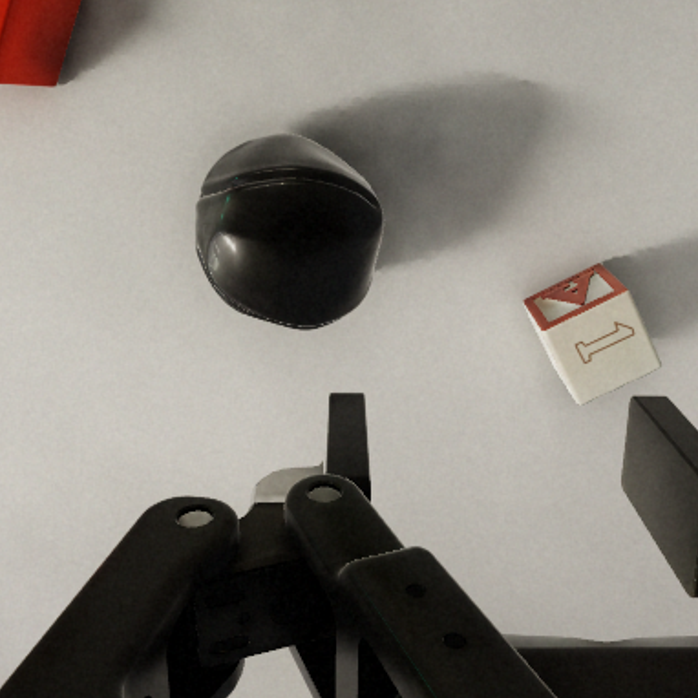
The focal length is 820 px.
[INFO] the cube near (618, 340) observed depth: 26.1 cm
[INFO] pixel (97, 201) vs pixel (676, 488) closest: pixel (676, 488)
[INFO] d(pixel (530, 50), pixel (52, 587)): 26.9 cm
